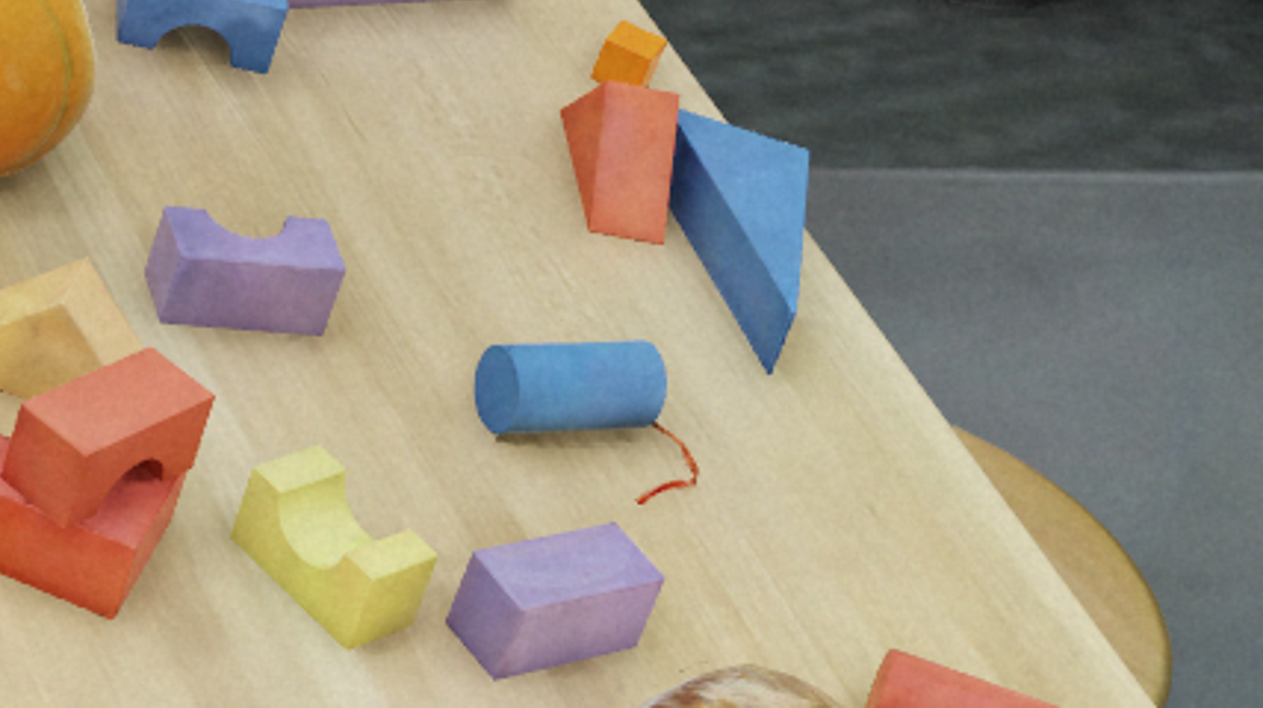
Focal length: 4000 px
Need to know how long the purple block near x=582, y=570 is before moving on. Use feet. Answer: 0.3 feet
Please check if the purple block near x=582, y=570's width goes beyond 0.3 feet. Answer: no
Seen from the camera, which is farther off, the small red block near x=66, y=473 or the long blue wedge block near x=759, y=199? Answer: the long blue wedge block
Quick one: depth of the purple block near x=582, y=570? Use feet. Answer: 5.3 feet
